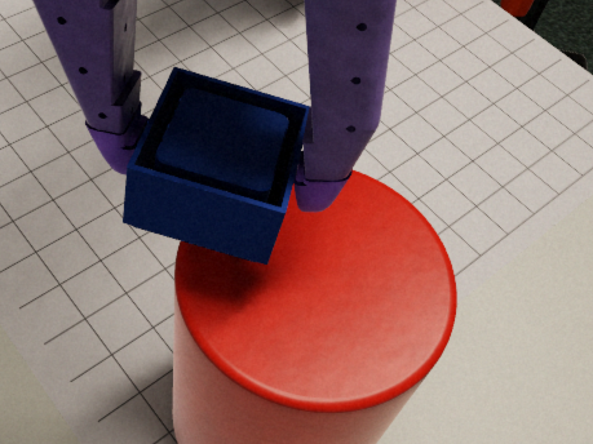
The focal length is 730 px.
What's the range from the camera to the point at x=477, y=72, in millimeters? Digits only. 359
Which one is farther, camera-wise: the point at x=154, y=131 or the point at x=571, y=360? point at x=571, y=360
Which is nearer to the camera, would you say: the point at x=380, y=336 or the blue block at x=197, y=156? blue block at x=197, y=156
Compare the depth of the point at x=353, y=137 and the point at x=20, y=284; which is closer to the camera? point at x=353, y=137
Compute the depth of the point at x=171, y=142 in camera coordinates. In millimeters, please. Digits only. 142
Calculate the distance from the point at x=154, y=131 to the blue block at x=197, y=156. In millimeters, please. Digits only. 13
